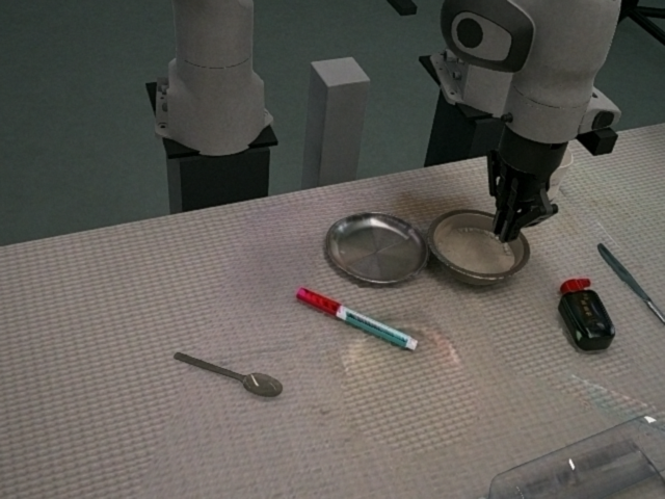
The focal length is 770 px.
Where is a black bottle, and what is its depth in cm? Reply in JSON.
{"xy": [588, 309], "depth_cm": 95.3}
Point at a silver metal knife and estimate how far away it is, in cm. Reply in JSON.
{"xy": [614, 262], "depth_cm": 106.9}
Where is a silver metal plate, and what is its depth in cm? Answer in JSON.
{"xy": [387, 255], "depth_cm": 104.0}
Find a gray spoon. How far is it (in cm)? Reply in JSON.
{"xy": [264, 383], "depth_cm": 86.8}
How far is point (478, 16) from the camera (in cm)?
79.7
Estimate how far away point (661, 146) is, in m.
1.29
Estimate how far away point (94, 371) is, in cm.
86.1
